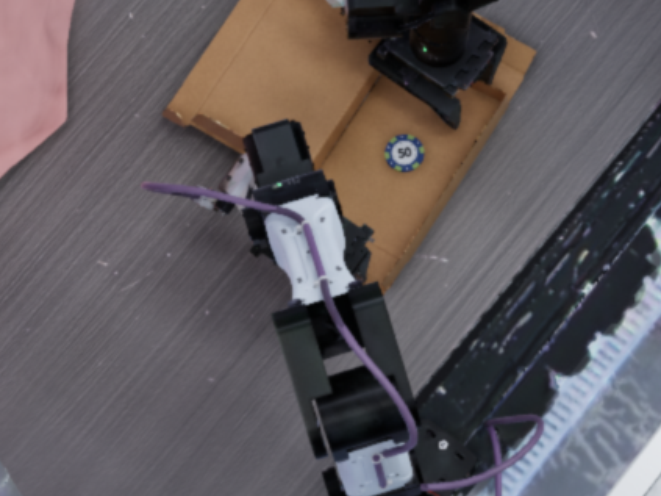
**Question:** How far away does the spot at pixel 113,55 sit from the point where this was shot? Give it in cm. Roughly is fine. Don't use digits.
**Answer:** two hundred forty-six centimetres

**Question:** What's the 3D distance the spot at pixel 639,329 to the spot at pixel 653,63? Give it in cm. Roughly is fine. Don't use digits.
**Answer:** twenty-eight centimetres

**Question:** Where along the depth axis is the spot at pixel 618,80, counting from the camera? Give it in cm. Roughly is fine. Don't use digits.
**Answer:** two hundred forty-one centimetres

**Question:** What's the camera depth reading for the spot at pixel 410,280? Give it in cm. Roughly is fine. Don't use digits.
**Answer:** two hundred thirty-six centimetres

